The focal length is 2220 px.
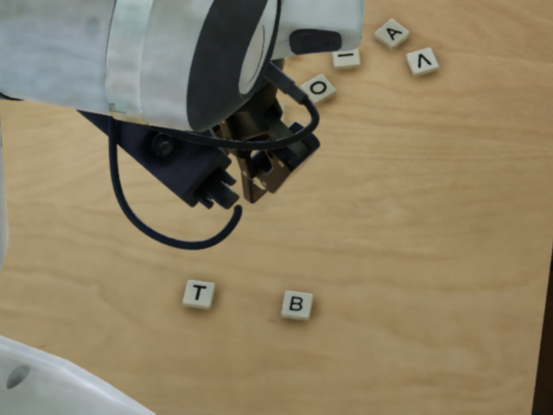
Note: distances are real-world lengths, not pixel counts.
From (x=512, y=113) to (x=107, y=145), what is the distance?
0.28m

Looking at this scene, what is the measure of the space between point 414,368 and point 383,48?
0.26 m

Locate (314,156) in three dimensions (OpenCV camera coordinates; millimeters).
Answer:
(27, -35, 1531)

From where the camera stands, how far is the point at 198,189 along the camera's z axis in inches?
49.98

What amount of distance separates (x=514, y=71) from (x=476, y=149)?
0.07 m

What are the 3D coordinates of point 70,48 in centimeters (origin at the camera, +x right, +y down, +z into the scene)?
(-10.7, -8.3, 115.7)

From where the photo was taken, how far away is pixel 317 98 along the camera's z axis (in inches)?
61.12

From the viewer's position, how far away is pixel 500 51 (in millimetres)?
1573

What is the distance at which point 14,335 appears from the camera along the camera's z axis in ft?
4.80

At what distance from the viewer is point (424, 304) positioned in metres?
1.47

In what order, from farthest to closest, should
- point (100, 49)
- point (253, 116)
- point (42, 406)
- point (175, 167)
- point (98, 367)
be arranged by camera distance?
point (98, 367), point (253, 116), point (175, 167), point (100, 49), point (42, 406)

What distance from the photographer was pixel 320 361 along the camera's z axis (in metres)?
1.45

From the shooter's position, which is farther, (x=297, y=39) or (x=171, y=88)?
(x=297, y=39)

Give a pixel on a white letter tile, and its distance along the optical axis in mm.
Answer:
[422, 59], 1567 mm

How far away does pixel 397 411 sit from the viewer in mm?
1423

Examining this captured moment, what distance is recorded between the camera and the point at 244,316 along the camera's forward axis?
146.5cm

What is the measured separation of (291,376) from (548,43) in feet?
1.05

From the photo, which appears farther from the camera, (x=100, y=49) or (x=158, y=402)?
(x=158, y=402)
